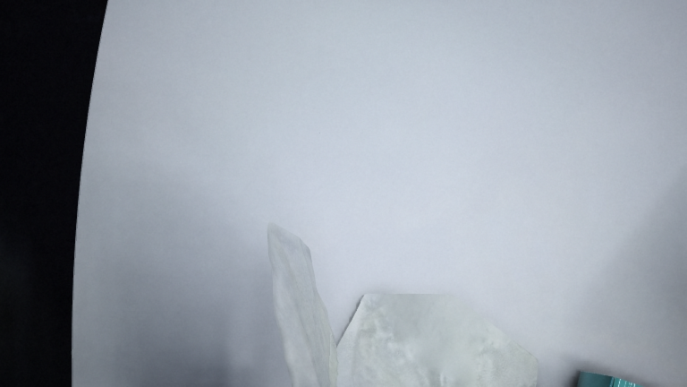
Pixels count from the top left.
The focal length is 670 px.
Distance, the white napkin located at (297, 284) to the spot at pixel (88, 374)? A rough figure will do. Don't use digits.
Nine inches.

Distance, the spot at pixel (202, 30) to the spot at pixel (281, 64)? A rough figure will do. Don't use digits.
Two inches.

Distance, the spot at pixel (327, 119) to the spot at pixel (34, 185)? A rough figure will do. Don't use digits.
Thirty-five inches.

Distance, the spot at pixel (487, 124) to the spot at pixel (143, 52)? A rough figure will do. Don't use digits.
Eight inches.

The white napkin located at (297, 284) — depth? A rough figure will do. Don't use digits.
Seven inches.

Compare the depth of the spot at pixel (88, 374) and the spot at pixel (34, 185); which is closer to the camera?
The spot at pixel (88, 374).

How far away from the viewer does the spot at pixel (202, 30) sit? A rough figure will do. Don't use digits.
Fifteen inches.

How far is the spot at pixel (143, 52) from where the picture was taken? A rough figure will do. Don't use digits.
Fifteen inches.

